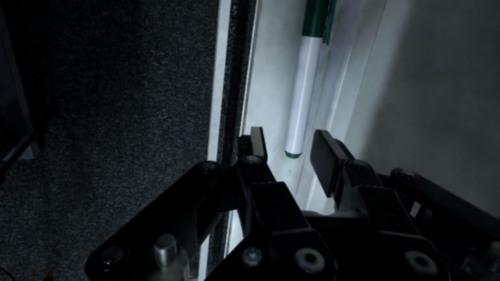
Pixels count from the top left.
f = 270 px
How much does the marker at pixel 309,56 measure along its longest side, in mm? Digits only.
108
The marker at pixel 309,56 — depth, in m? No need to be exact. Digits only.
0.21
